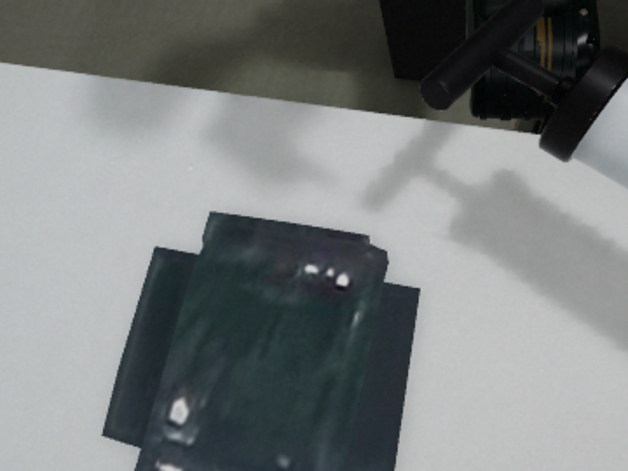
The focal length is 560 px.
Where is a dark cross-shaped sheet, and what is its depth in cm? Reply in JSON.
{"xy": [224, 403], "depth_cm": 28.2}
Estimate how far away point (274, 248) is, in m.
0.302
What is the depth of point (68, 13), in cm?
146.2
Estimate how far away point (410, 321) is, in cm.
27.2
